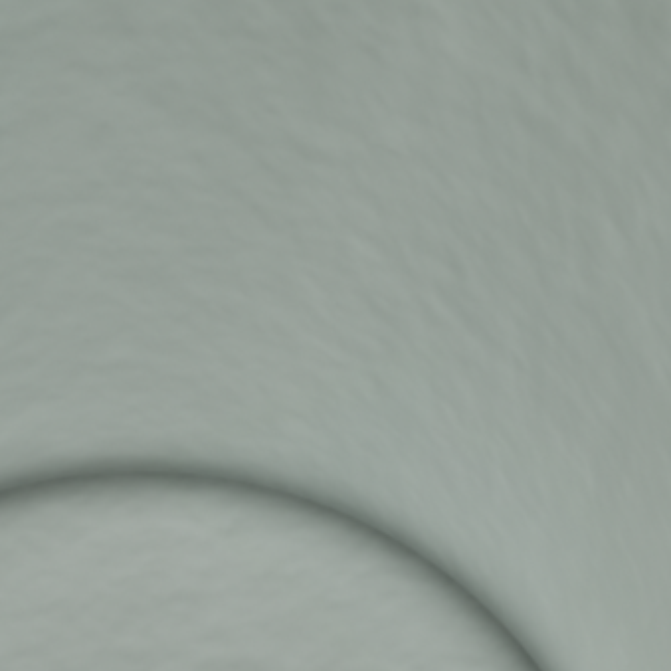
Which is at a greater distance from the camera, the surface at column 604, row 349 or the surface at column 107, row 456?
the surface at column 107, row 456
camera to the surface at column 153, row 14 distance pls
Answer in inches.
3.4 in
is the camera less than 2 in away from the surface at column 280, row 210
no
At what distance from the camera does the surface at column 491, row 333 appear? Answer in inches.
3.6 in
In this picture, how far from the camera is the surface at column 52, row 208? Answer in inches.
3.8 in
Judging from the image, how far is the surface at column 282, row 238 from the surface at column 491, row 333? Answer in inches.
0.5 in
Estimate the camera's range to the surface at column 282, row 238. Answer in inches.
3.8 in
